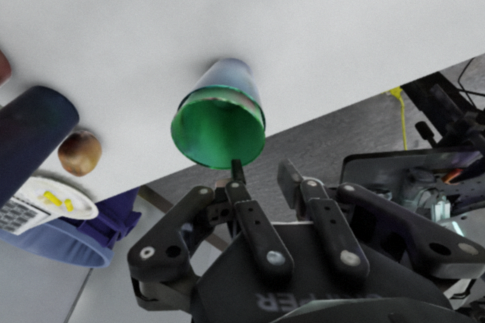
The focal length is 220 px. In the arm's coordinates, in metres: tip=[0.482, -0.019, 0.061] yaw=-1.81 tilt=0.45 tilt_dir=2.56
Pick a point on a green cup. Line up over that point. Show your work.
Green cup: pixel (205, 137)
Going straight down, the gripper lands at: (259, 143)
Offset right in the image ≈ -0.054 m
Offset up in the image ≈ -0.019 m, after correcting for the viewing angle (in raw pixels, the point is above the landing spot)
Image right, in the arm's axes = (cos(yaw), sin(yaw)) = (cos(-1.81), sin(-1.81)) = (-0.237, -0.972)
Image up, in the arm's axes = (-sin(yaw), cos(yaw)) = (0.972, -0.237)
Move = offset right · image right + offset up · image up = -0.054 · (-0.237, -0.972) + (-0.019) · (0.972, -0.237) = (-0.006, 0.057) m
Goal = tip + move = (0.482, -0.019) + (-0.006, 0.057) = (0.476, 0.038) m
Distance to move = √((-0.006)² + 0.057²) = 0.057 m
Lined up before moving (within 0.02 m)? 0.057 ≥ 0.02, so no
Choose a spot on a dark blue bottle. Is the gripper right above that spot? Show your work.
Dark blue bottle: pixel (48, 120)
Going straight down, the gripper lands at: (259, 143)
Offset right in the image ≈ -0.257 m
Offset up in the image ≈ -0.032 m, after correcting for the viewing angle (in raw pixels, the point is above the landing spot)
Image right, in the arm's axes = (cos(yaw), sin(yaw)) = (cos(-1.81), sin(-1.81)) = (-0.237, -0.972)
Image up, in the arm's axes = (-sin(yaw), cos(yaw)) = (0.972, -0.237)
Move = offset right · image right + offset up · image up = -0.257 · (-0.237, -0.972) + (-0.032) · (0.972, -0.237) = (0.030, 0.257) m
Goal = tip + move = (0.482, -0.019) + (0.030, 0.257) = (0.512, 0.238) m
Distance to move = √(0.030² + 0.257²) = 0.259 m
Lined up (within 0.02 m)? 0.259 ≥ 0.02, so no
